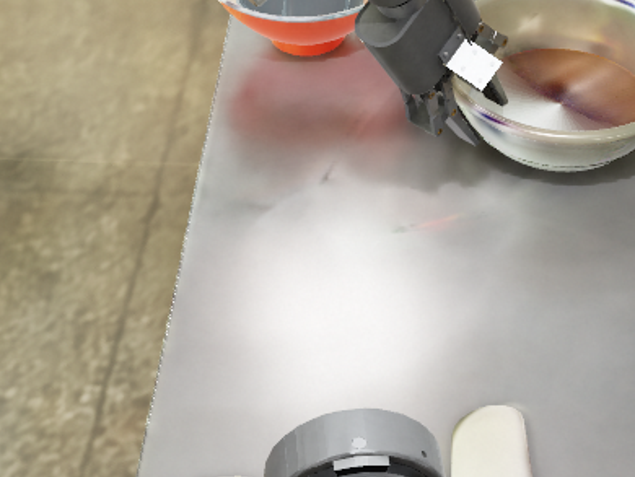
As seen in the photo, which lies farther from the camera: the point at (280, 318) or the point at (404, 122)? Answer: In this photo, of the point at (280, 318) and the point at (404, 122), the more distant one is the point at (404, 122).
Compute the depth of the point at (419, 363) in camera coordinates. Answer: From the viewpoint of this photo, the point at (419, 363) is 42.4 in away.
The point at (596, 253) — depth? Answer: The point at (596, 253) lies at roughly 45.5 in from the camera.
Tell me the distance from the camera to the point at (266, 301). Answer: Seen from the camera, the point at (266, 301) lies at a depth of 44.5 in.
Compute the depth of the point at (512, 126) in camera coordinates. Answer: The point at (512, 126) lies at roughly 45.1 in from the camera.
How far away does the point at (448, 205) sit from the point where this was shot? Answer: The distance from the camera to the point at (448, 205) is 47.4 in.
Now find how far the point at (419, 363) is from the point at (280, 318). Answer: The estimated distance from the point at (419, 363) to the point at (280, 318) is 4.8 in.
